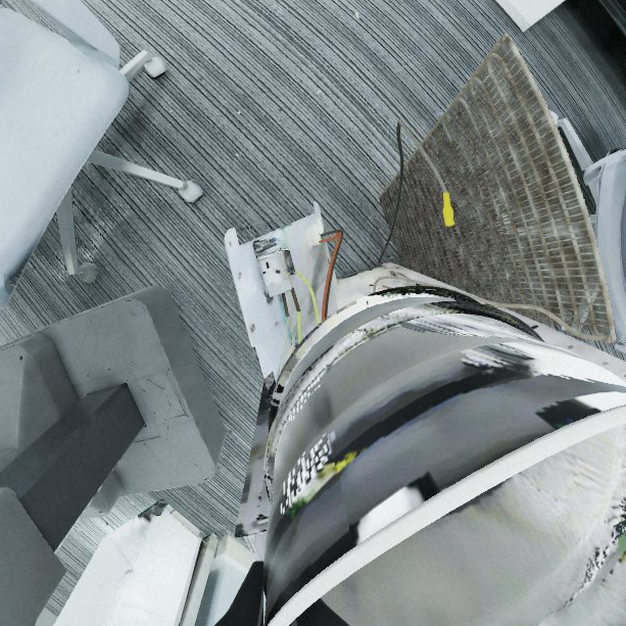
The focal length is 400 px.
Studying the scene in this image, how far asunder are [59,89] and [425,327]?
0.685 m

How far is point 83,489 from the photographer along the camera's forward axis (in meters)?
0.576

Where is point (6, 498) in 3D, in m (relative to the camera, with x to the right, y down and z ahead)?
(-0.394, 0.258, 0.383)

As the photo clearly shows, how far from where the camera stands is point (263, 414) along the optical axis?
39.4 centimetres

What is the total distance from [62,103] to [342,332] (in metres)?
0.631

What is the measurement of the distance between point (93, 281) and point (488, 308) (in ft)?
3.615

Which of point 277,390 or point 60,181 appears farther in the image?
point 60,181

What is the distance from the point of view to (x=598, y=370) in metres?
0.095

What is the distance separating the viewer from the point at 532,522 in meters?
0.175

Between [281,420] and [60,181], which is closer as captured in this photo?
[281,420]

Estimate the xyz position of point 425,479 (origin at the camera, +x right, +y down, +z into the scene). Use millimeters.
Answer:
(22, 32, 71)

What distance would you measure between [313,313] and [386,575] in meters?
0.393

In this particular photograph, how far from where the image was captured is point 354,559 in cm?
6.1

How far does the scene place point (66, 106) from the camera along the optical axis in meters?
0.505

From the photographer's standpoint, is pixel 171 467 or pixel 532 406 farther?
pixel 171 467

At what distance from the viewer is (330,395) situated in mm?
136

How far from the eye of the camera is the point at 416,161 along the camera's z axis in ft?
1.994
